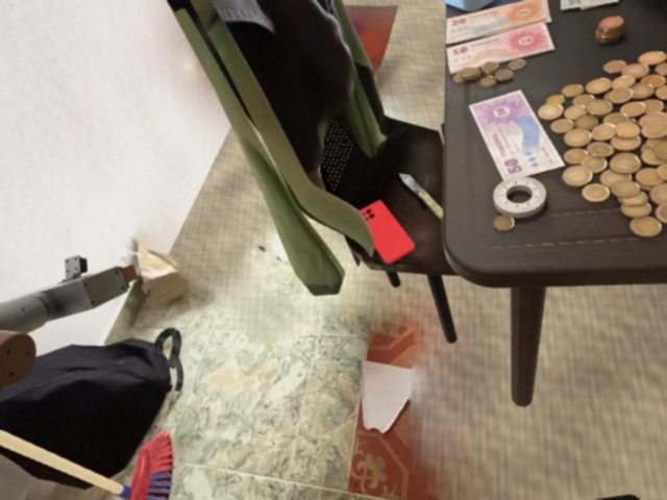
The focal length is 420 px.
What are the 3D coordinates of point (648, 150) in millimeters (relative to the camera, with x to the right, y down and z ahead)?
(320, -101, 424)

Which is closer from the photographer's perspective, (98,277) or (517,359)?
(98,277)

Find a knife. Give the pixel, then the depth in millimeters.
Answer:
(439, 210), 884 millimeters

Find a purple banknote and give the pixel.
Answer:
[515, 140]

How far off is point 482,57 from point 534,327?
0.41m

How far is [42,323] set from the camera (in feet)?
1.83

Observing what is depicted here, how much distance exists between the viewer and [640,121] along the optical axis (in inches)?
17.69

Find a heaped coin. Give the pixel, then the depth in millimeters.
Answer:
(606, 131), 455 millimeters

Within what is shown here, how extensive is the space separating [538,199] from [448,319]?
0.63m

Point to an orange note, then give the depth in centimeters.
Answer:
[496, 21], 64.0 centimeters

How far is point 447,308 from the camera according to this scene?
98.4cm

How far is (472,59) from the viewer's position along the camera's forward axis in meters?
0.60

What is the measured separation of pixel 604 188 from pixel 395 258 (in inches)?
18.40

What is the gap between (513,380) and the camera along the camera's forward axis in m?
0.88

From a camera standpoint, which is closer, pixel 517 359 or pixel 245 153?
pixel 245 153

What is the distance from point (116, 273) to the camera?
642 millimetres

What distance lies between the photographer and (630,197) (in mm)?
400

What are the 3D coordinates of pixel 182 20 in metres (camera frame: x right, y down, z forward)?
(-0.180, -0.275, 0.500)

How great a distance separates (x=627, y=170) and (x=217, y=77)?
0.49m

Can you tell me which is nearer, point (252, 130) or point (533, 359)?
point (252, 130)

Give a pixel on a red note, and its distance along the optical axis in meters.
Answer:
(496, 49), 0.601 meters

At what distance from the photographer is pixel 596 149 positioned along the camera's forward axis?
44.3 cm
